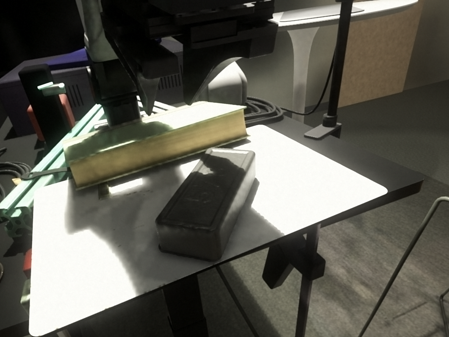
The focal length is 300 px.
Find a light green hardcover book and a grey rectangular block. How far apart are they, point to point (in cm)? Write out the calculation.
Light green hardcover book: pixel (146, 143), depth ≈ 33.0 cm
Grey rectangular block: pixel (198, 216), depth ≈ 21.7 cm
Offset across the image ≈ 9.4 cm
Depth offset = 33.0 - 21.7 = 11.3 cm
Distance = √(offset across the image² + depth offset²) = √(9.4² + 11.3²) = 14.7 cm
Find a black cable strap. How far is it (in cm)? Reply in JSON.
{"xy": [56, 170], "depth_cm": 38.7}
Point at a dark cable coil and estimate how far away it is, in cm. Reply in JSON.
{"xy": [249, 121], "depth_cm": 57.6}
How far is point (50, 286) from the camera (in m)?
0.215
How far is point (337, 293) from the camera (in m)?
1.359
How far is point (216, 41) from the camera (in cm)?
17.0
